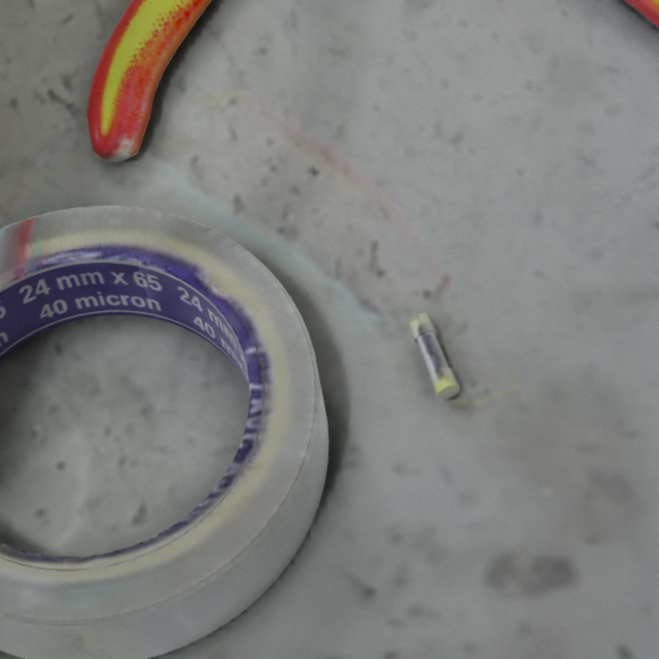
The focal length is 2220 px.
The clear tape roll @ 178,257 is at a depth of 49.7 centimeters.
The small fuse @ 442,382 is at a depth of 49.7 centimeters.
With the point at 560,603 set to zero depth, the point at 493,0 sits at 7.9 centimeters.
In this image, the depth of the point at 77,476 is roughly 50.2 centimeters.
